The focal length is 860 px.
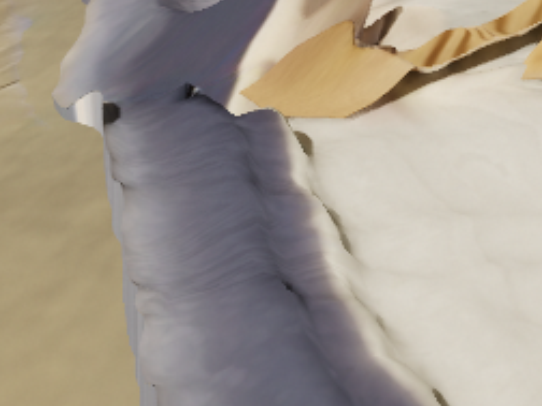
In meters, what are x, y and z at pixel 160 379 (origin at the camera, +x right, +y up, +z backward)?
(-0.025, -0.042, -0.213)

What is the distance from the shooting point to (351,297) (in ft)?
0.708

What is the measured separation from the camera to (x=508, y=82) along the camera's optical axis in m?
0.304

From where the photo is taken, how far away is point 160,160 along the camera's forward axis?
314 mm

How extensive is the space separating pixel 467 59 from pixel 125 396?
0.184 m

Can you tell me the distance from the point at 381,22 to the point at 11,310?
0.179m

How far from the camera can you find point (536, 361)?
7.42 inches

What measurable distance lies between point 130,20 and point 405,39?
13.8 centimetres

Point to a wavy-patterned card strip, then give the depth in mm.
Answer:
[340,67], 333 mm

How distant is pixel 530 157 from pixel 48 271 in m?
0.168

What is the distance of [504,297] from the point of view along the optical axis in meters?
0.212

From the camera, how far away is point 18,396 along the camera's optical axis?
26.2cm

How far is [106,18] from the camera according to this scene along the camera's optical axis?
431 mm

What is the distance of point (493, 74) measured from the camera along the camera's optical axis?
1.017 feet

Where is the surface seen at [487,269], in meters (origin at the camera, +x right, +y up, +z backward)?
(0.058, -0.018, -0.222)
